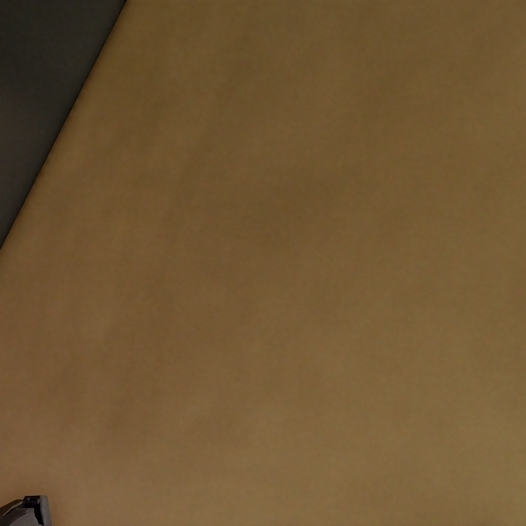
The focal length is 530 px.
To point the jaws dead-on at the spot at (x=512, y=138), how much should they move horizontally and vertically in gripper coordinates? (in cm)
right by 4.6 cm; up by 5.9 cm
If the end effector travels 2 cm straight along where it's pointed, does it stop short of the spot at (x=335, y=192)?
yes
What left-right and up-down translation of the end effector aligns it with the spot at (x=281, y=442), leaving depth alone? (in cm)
left by 0.5 cm; up by 0.2 cm
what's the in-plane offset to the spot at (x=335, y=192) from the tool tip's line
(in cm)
right by 0.7 cm; up by 4.8 cm
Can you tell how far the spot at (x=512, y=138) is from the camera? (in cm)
11.8 cm
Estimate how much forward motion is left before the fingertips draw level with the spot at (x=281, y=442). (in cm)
1.9 cm
